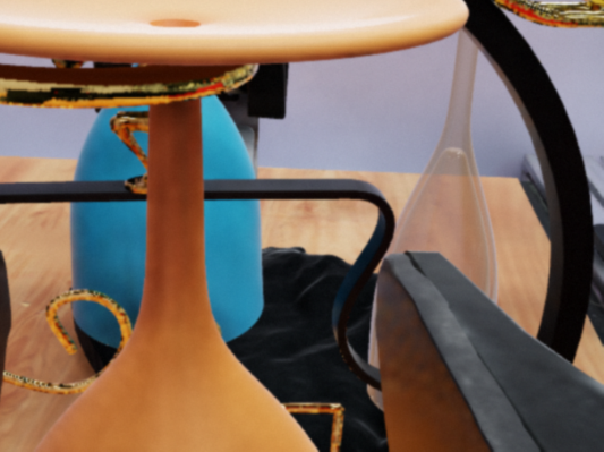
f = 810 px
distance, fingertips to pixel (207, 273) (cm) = 20.6
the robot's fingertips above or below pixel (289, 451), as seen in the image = above
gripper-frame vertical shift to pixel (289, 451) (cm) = down: 3.0
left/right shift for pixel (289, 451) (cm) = right: 1.3
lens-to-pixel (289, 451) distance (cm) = 13.2
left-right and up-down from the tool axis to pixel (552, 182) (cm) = right: 9.4; down: 1.7
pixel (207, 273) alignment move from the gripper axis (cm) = left: 0.8; down: 7.1
